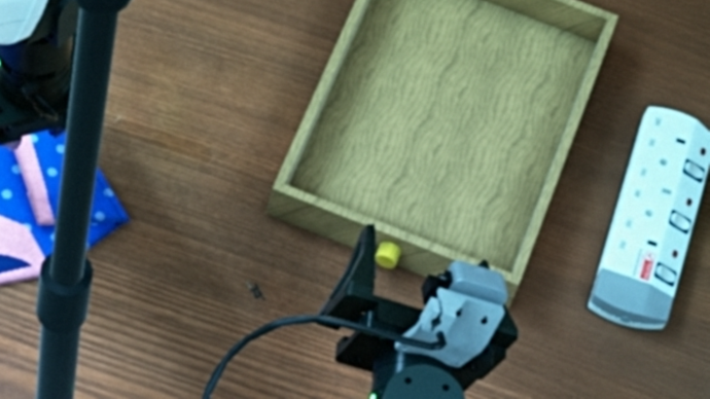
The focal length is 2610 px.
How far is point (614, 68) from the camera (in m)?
2.313
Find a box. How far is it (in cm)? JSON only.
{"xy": [475, 134], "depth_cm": 225.6}
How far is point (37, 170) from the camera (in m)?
2.182
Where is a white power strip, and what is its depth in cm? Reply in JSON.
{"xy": [679, 142], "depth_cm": 224.8}
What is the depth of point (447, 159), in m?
2.239
